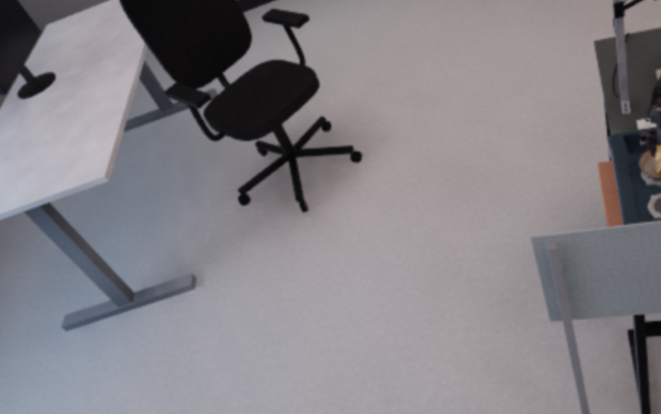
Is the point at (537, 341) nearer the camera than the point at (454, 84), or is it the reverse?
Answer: the point at (537, 341)
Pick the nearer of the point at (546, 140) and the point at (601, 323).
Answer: the point at (601, 323)
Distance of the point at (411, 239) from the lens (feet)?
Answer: 8.7 feet
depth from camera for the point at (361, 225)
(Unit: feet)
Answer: 9.2 feet
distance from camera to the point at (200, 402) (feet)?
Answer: 8.1 feet
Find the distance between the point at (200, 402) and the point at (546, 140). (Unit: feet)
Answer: 5.9 feet
